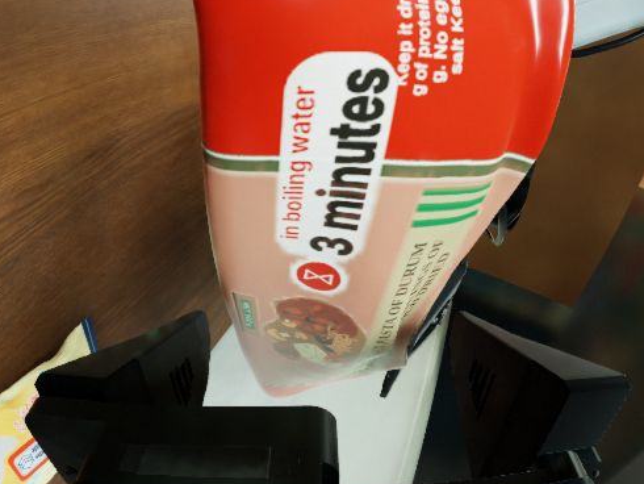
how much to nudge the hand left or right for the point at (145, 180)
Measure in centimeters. 19.0 centimeters to the left
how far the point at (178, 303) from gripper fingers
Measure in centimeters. around 42.9 centimeters
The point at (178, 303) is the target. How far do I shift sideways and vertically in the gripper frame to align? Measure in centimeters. 20.4 centimeters to the left / 19.7 centimeters down
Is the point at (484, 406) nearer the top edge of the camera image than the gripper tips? no
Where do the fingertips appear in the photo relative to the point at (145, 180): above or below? below
